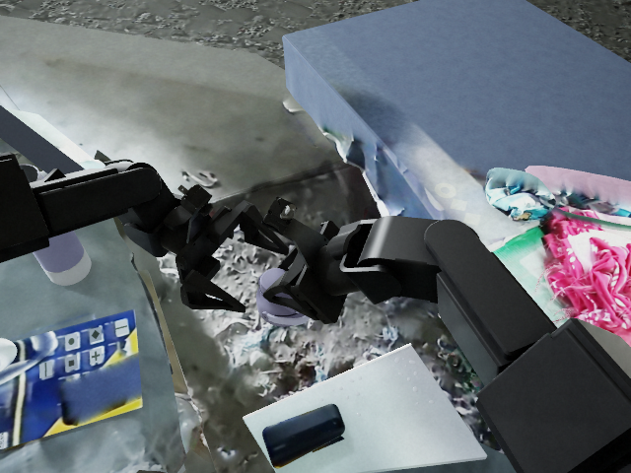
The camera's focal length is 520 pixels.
The black power bank @ <297, 438> lies at roughly 81.7cm from the camera.
The white rectangular slab @ <372, 396> lies at roughly 87.6cm from the camera.
The surface at <166, 205> lies at roughly 67.8cm from the camera.
The teal rag @ <524, 190> lies at roughly 69.9cm from the camera.
The surface at <325, 381> lies at roughly 89.3cm from the camera.
